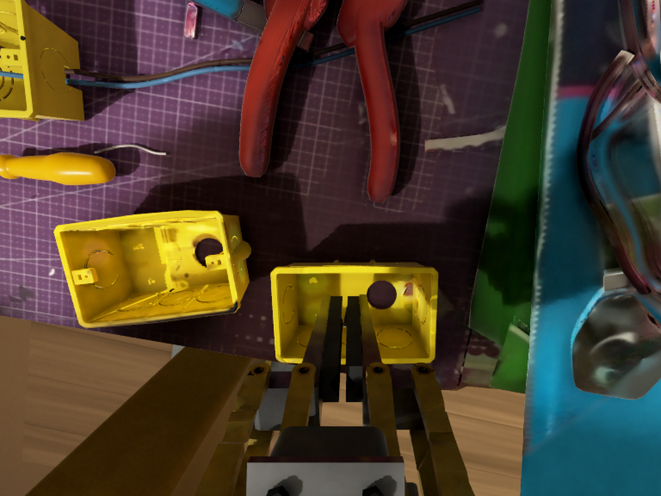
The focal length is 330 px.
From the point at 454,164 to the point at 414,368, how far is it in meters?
0.156

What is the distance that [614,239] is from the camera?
0.166 m

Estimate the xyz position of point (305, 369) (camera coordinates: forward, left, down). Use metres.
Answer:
(0.137, 0.010, 0.051)

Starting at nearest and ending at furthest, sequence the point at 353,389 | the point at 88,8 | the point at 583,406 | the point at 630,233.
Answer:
the point at 353,389, the point at 630,233, the point at 583,406, the point at 88,8

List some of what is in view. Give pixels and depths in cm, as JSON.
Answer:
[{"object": "blue wire", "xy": [225, 69], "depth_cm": 22.6}, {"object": "yellow handled screwdriver", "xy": [85, 166], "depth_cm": 22.7}, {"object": "red handled pliers", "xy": [375, 20], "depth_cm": 19.4}, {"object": "yellow box", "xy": [156, 250], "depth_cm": 25.5}]

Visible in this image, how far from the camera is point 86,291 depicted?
22.5cm

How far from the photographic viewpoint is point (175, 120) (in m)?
0.239

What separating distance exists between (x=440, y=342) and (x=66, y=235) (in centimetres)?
26.7

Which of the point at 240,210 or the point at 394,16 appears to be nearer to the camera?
the point at 394,16

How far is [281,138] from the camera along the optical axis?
0.236 meters

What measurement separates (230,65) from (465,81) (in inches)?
6.38

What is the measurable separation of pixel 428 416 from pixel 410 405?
0.023 meters

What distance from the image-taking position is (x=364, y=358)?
147 millimetres

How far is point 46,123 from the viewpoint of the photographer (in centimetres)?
24.6

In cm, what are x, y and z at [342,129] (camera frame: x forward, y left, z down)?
(23.1, -0.9, -8.4)

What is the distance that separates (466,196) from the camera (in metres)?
0.233

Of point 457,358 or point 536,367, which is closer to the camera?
point 536,367

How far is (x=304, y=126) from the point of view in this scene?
9.17 inches
